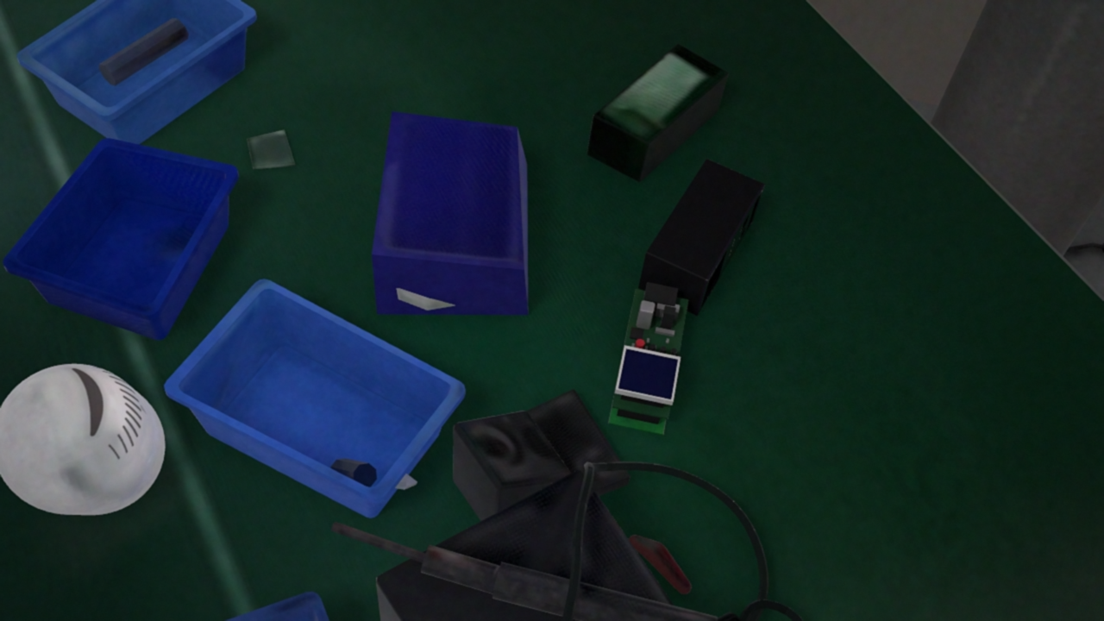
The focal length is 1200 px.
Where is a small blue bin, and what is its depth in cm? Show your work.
Location: (153, 240)
Edges: (76, 312), (167, 150)
Span in pixels = √((167 − 76)² + (312 − 150)²) = 186 px
Real span ≈ 11.8 cm
Distance = focal length × real span / span in pixels = 1200 × 11.8 / 186 = 76.1 cm
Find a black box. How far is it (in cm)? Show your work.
Location: (676, 90)
Edges: (601, 162), (711, 63)
Span in pixels = √((711 − 601)² + (162 − 63)²) = 148 px
Real span ≈ 11.0 cm
Distance = focal length × real span / span in pixels = 1200 × 11.0 / 148 = 89.2 cm
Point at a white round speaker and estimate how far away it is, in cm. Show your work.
Location: (103, 458)
Edges: (82, 363), (82, 514)
Span in pixels = 514 − 363 = 151 px
Real span ≈ 8.0 cm
Distance = focal length × real span / span in pixels = 1200 × 8.0 / 151 = 63.6 cm
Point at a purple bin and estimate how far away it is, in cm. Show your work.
Location: (453, 267)
Edges: (449, 118), (449, 314)
Span in pixels = 314 − 118 = 196 px
Real span ≈ 13.1 cm
Distance = focal length × real span / span in pixels = 1200 × 13.1 / 196 = 80.2 cm
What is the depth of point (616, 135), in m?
0.832
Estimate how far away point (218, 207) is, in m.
0.757
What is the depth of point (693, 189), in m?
0.800
